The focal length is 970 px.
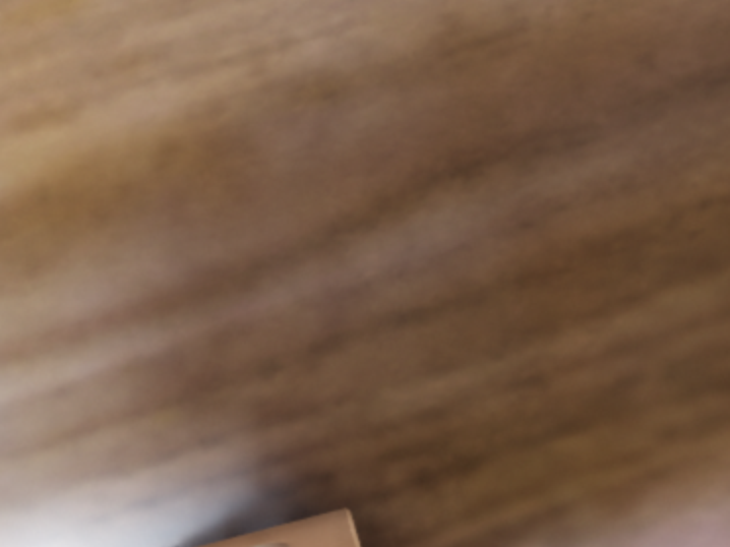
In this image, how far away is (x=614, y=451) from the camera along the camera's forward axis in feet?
0.484

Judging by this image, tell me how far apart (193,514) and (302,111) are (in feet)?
0.204

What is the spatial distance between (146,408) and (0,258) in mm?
31

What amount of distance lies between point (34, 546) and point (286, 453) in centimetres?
3.9

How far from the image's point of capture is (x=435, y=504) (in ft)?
0.476

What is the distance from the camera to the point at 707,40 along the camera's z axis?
15.1 centimetres

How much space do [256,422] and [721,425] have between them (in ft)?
0.226

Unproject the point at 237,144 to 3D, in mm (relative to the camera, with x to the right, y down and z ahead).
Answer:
(-19, -19, 145)

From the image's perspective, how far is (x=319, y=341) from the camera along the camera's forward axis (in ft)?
0.475

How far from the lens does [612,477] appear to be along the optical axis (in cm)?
14.7

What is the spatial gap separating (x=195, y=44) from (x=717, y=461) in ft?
0.326

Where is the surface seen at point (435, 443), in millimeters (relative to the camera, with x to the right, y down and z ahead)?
(10, 25, 145)

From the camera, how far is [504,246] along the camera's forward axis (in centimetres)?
14.7

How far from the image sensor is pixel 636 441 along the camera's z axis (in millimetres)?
148

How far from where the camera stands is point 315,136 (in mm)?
146

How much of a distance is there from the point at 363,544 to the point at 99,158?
0.069 m

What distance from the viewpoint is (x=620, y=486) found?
0.484 ft

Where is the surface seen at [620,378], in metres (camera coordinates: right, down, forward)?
(0.038, 0.016, 0.148)
